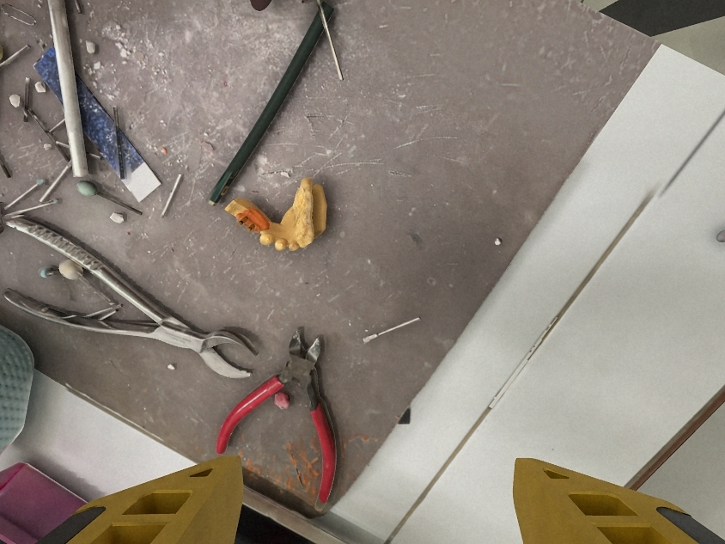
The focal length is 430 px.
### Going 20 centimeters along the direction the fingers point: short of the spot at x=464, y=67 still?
No

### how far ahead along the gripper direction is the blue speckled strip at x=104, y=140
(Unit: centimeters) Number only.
17.2

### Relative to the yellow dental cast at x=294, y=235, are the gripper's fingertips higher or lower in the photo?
Lower

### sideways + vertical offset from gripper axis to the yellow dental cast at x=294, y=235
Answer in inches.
1.8 left; 1.3 up

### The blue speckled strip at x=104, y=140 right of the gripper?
No

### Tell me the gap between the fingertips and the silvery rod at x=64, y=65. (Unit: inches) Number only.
10.9

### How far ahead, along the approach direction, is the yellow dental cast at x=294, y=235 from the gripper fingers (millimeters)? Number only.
139

